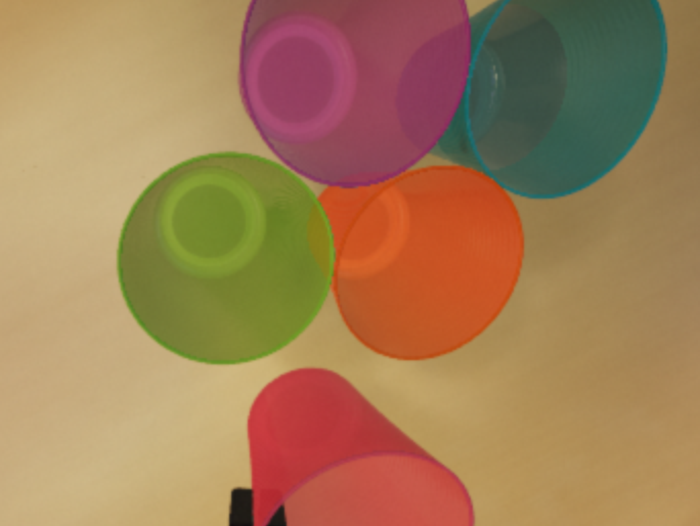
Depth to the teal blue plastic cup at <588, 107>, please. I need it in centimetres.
About 22.9 centimetres.

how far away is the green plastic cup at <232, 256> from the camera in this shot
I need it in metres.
About 0.247 metres.

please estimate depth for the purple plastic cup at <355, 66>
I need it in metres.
About 0.241 metres.

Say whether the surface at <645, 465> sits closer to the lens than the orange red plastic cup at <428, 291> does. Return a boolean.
False

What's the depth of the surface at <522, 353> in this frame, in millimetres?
About 329 millimetres.

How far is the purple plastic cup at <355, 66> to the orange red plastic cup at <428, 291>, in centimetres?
About 10.7 centimetres.

